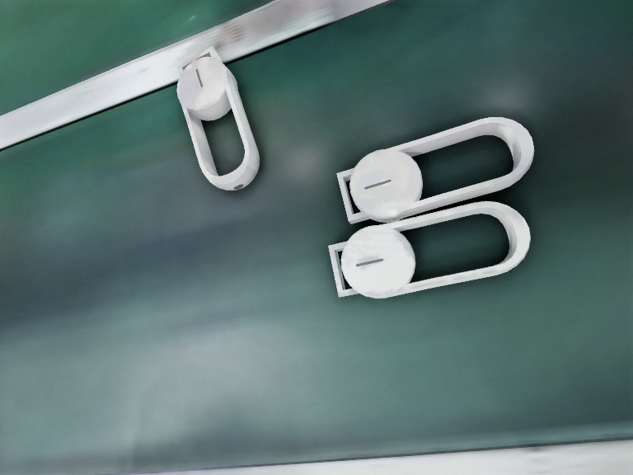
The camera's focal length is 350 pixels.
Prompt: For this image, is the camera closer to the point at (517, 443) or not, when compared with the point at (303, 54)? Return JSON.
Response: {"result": true}

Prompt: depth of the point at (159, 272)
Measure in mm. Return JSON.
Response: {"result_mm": 372}

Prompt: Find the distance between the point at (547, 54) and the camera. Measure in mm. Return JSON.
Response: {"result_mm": 297}

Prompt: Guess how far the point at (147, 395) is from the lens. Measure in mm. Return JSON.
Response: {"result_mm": 356}

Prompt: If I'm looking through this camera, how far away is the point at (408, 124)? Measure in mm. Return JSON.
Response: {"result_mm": 322}

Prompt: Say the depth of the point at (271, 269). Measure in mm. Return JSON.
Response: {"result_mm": 338}

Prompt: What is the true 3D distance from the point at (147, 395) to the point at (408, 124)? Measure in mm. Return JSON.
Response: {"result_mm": 373}

